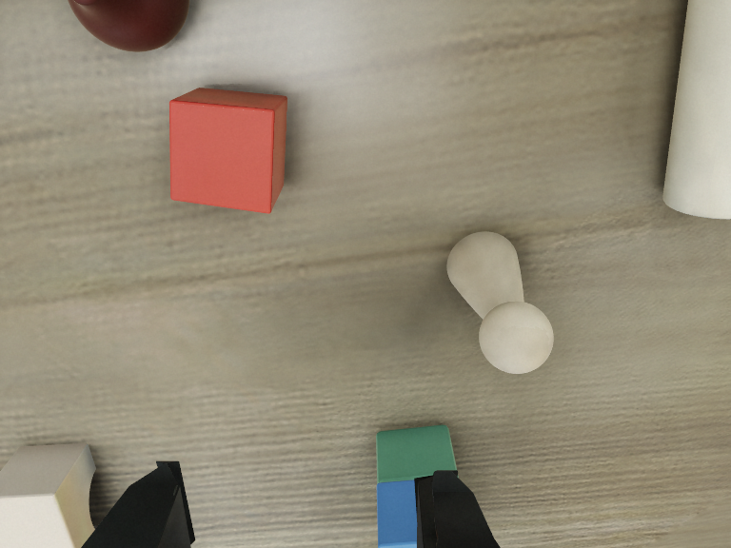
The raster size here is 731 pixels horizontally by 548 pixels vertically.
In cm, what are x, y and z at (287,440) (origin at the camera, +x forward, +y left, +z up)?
(24.1, 3.2, -6.9)

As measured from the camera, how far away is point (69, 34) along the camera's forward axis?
0.578 ft

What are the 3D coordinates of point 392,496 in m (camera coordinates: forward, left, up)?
(0.203, -0.010, -0.078)

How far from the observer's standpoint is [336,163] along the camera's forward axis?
0.192 m

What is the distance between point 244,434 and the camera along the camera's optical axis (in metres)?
0.239

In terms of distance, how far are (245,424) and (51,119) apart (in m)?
0.133

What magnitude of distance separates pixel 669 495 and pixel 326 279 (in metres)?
0.180

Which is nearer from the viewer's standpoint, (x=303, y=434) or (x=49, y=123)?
(x=49, y=123)

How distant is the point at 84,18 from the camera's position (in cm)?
15.4

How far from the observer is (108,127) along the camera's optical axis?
0.188m

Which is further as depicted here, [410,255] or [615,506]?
[615,506]

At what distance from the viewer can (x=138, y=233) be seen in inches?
7.98

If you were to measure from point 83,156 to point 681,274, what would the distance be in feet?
0.697

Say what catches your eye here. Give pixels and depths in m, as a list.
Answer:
- green block (422, 459): 0.219 m
- red cube (229, 147): 0.160 m

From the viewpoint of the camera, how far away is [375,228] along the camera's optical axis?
20.2 cm

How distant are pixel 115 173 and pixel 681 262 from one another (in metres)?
0.200

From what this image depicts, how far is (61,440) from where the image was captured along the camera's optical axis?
0.790ft

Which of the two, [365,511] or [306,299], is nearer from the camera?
[306,299]
